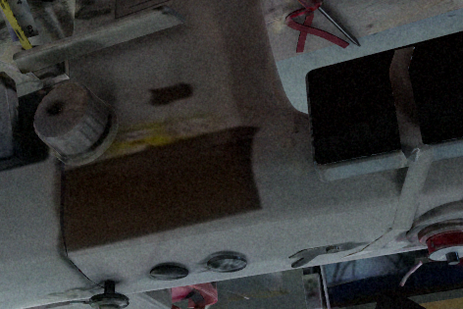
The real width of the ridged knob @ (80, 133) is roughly 45 millimetres.
